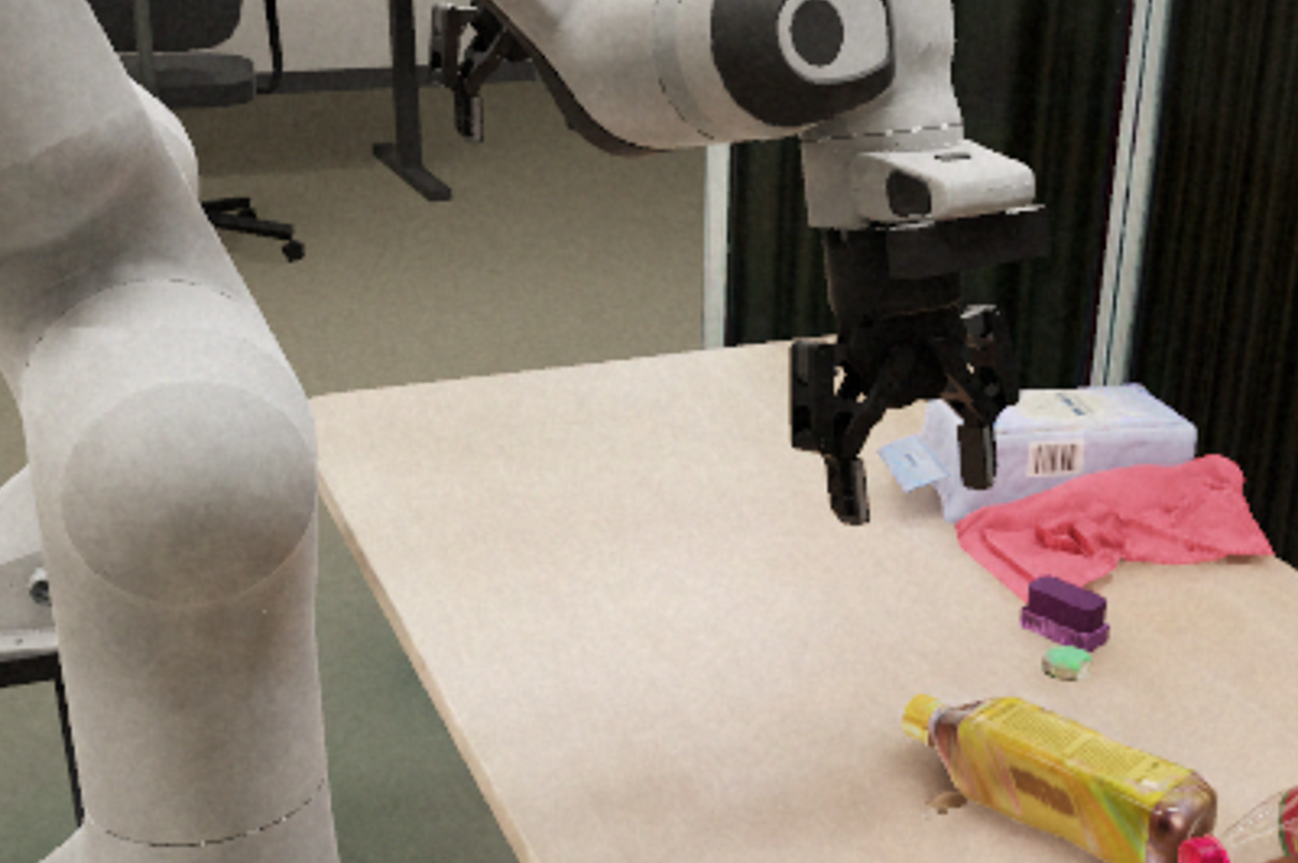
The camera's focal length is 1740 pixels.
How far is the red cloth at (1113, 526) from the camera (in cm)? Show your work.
Physical span: about 24.3 cm
Edges: (970, 555), (1245, 501)
Span in pixels = sqrt((1245 - 970)^2 + (555 - 501)^2) = 280 px
Distance = focal length * physical span / span in pixels = 1740 * 24.3 / 280 = 151.0 cm
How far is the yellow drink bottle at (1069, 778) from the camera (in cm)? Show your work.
Physical span: about 6.7 cm
Edges: (1048, 830), (1090, 730)
Span in pixels = sqrt((1090 - 1048)^2 + (830 - 730)^2) = 108 px
Distance = focal length * physical span / span in pixels = 1740 * 6.7 / 108 = 107.9 cm
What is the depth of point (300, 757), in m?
0.808
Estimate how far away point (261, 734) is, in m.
0.781
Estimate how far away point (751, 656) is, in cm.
127.9
